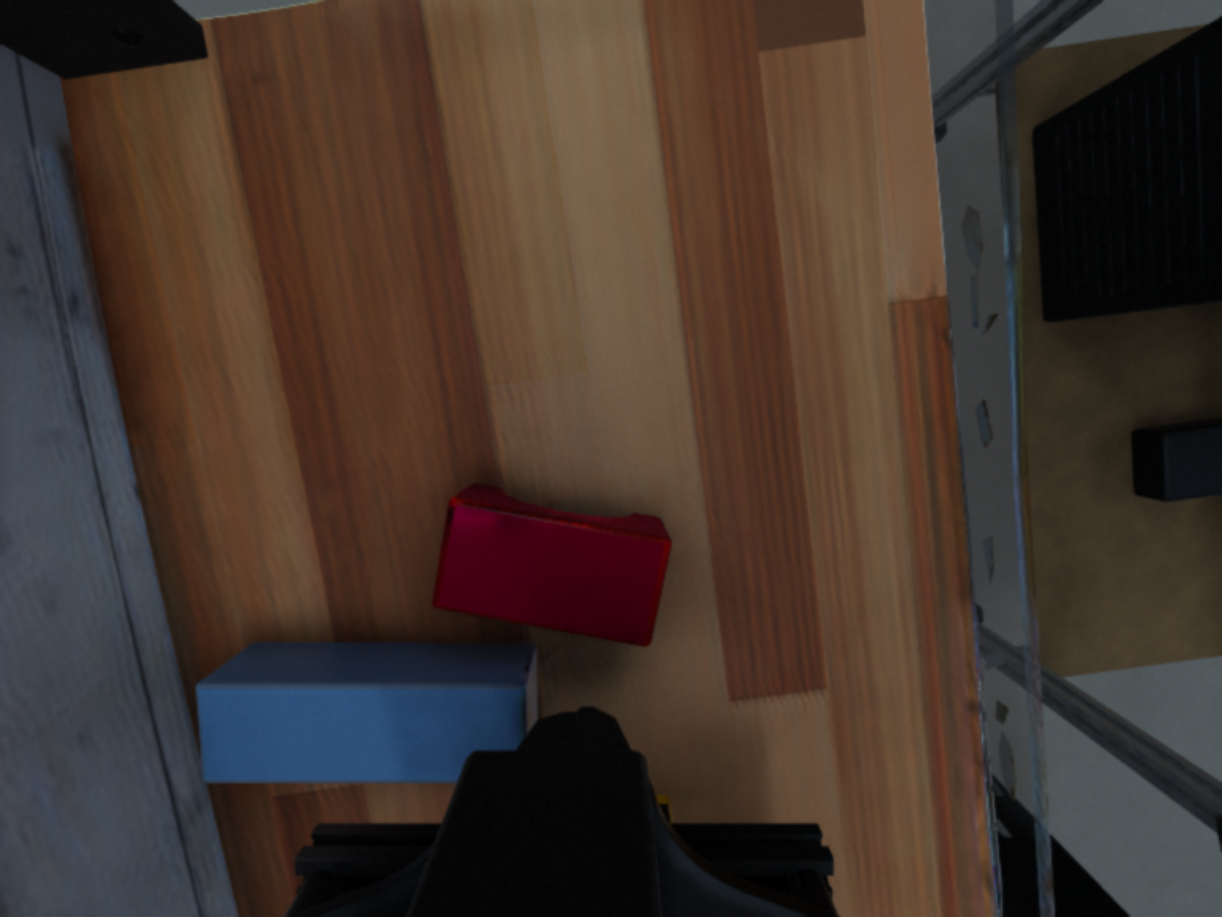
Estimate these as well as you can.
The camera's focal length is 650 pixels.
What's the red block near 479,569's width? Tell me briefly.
I'd estimate 3.1 centimetres.

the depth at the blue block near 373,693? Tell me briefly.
17.4 centimetres.

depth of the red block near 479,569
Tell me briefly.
I'd estimate 16.9 centimetres.

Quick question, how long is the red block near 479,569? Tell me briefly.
Estimated 5.9 centimetres.

